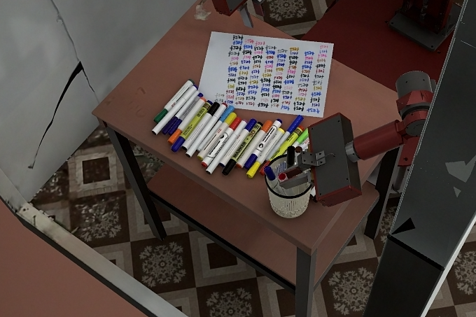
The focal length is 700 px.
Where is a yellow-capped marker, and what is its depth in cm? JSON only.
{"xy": [253, 170], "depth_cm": 153.0}
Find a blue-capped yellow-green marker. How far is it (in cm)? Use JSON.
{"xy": [204, 108], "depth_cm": 160.3}
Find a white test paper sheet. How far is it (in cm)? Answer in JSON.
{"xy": [245, 59], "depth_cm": 167.4}
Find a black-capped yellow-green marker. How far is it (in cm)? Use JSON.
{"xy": [250, 138], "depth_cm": 156.3}
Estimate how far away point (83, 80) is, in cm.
230.9
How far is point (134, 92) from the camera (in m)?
1.66
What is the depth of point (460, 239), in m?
0.59
